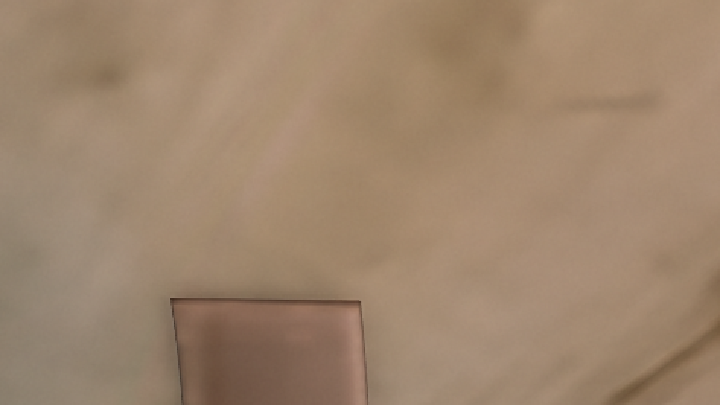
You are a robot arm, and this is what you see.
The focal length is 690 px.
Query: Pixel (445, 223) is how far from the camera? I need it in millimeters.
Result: 126 mm.
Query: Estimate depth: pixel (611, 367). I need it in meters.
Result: 0.146 m.
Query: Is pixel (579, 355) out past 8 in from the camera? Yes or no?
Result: No.
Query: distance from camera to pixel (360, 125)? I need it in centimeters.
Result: 11.5 cm.
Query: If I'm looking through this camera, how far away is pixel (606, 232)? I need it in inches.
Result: 5.1 in.
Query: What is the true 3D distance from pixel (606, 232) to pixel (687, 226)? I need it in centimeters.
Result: 1.4 cm.
